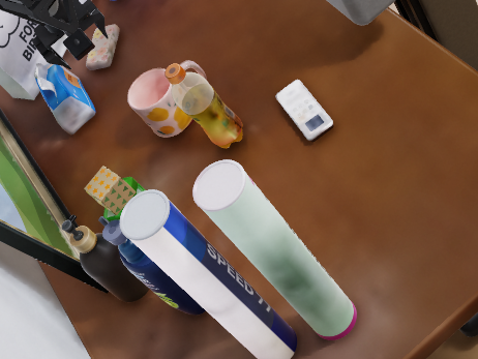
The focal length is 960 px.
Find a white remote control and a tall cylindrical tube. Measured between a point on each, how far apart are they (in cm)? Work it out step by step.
White remote control: pixel (320, 122), depth ≈ 163.4 cm
Tall cylindrical tube: pixel (285, 269), depth ≈ 124.6 cm
Gap across the image ≈ 20.5 cm
Depth gap = 163.4 - 124.6 = 38.8 cm
Straight-line distance = sqrt(gap across the image^2 + depth gap^2) = sqrt(20.5^2 + 38.8^2) = 43.9 cm
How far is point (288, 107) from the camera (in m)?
1.69
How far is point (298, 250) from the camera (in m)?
1.25
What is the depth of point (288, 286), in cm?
127.7
